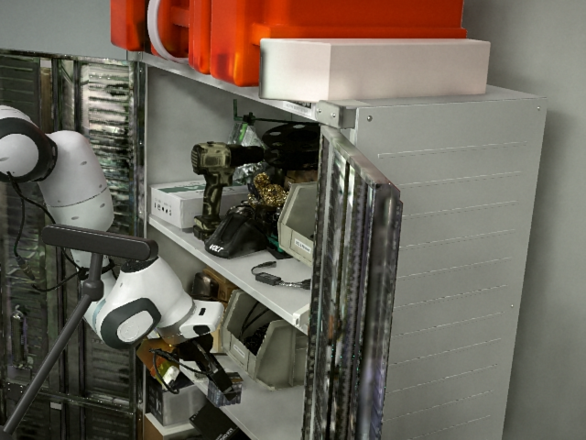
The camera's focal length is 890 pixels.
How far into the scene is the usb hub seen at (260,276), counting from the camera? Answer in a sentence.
That's 1.86 metres.
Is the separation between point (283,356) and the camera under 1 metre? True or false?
false
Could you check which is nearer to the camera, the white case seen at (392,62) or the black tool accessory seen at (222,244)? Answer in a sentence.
It looks like the white case is nearer.
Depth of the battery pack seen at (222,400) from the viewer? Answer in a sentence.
The depth is 1.77 metres.
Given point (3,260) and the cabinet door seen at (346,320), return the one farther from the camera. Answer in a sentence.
Point (3,260) is the farther one.
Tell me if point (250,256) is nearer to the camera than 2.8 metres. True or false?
true
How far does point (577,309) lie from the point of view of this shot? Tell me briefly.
1.75 metres, roughly.
